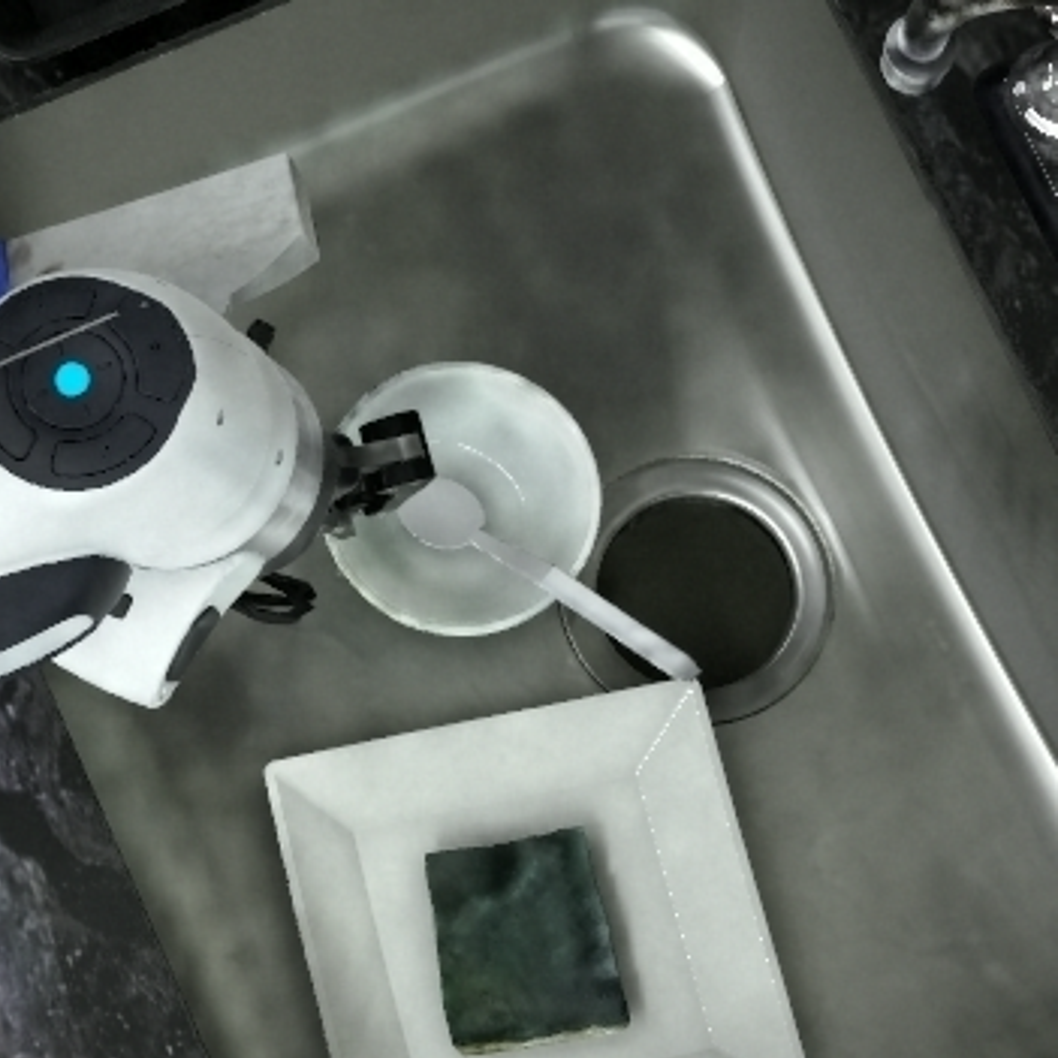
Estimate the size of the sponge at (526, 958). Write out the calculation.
Physical size ≈ 8.4 cm
Endpoints: (506, 844), (542, 1045)
Apparent size = sqrt((542 - 506)^2 + (1045 - 844)^2) = 204 px
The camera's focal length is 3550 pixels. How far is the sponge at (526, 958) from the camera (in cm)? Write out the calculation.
Distance from the camera = focal length * physical size / apparent size = 3550 * 8.4 / 204 = 146.2 cm
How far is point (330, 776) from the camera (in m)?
1.479
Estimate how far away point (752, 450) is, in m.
1.528
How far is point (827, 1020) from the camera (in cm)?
146.9
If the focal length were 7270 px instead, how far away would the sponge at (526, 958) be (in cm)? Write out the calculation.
Distance from the camera = focal length * physical size / apparent size = 7270 * 8.4 / 204 = 299.4 cm
